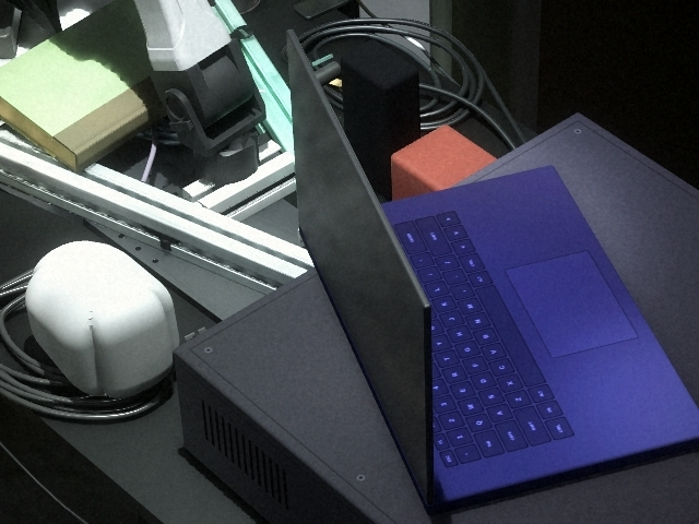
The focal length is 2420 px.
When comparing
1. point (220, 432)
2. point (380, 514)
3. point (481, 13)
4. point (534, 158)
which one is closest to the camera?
point (380, 514)

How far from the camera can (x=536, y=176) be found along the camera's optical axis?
85.02 inches

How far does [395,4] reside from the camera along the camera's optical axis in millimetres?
3460

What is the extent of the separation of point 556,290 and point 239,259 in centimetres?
33.2

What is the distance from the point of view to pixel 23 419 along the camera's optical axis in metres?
3.394

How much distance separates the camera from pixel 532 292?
204.6 centimetres

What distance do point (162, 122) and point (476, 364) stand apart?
56.2 centimetres

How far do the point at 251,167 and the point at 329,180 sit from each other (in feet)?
1.178

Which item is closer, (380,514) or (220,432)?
(380,514)

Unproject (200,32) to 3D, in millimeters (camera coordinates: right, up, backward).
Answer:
(-138, 212, -2235)

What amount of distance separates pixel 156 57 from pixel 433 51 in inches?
55.19

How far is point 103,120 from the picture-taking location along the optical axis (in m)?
2.329

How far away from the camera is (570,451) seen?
1906 mm

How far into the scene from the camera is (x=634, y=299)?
2057mm

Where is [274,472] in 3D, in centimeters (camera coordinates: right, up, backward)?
(-6.1, -17.2, -198.3)

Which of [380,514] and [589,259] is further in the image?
[589,259]

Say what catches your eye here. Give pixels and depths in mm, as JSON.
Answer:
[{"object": "laptop", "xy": [439, 328], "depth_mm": 2017}, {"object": "dark cable coil", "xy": [38, 403], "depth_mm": 2153}, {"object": "white case", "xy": [118, 319], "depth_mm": 2071}]

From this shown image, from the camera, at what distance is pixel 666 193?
7.082ft
